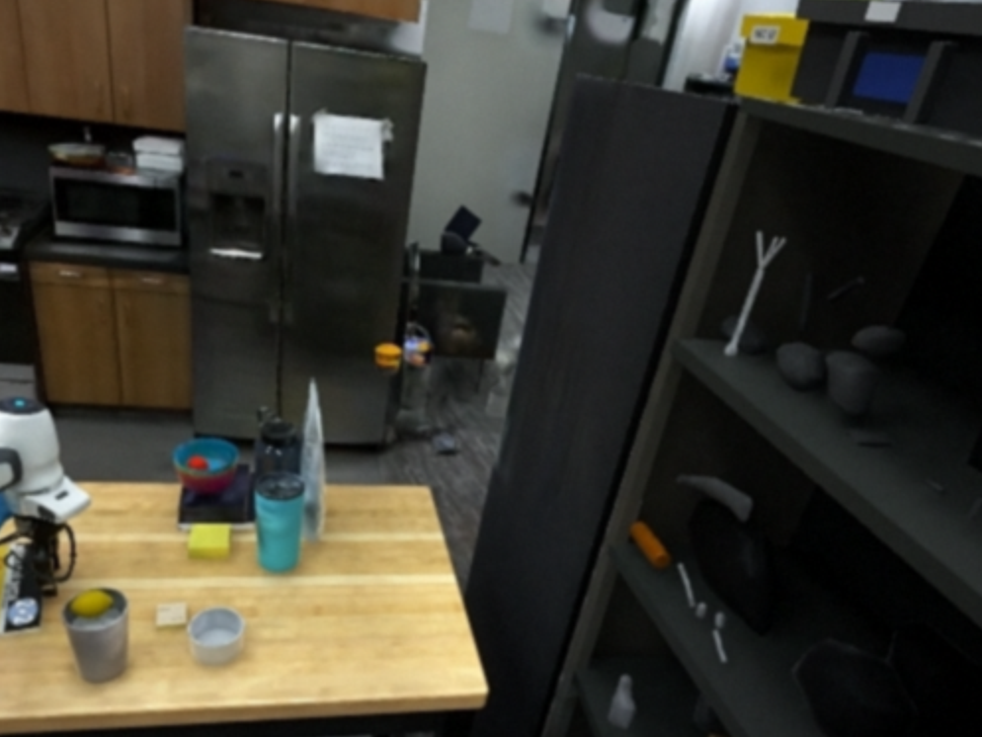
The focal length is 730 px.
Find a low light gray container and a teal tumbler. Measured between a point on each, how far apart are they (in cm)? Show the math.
Low light gray container: at (210, 637), depth ≈ 119.9 cm
Teal tumbler: at (277, 542), depth ≈ 131.7 cm
Offset in the image plane ≈ 16.4 cm
Depth offset = 131.7 - 119.9 = 11.8 cm
Straight-line distance = sqrt(offset in the image plane^2 + depth offset^2) = sqrt(16.4^2 + 11.8^2) = 20.2 cm
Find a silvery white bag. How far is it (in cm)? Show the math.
Location: (313, 485)
Opposite edges: (313, 377), (313, 542)
Size in the image = 542 - 377 = 165 px
Physical size ≈ 32.9 cm
Distance = focal length * physical size / size in the image = 730 * 32.9 / 165 = 145.6 cm
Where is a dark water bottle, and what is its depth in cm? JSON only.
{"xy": [275, 453], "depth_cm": 138.9}
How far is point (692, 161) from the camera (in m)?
1.149
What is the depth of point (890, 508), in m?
0.787
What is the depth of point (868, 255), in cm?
122.2
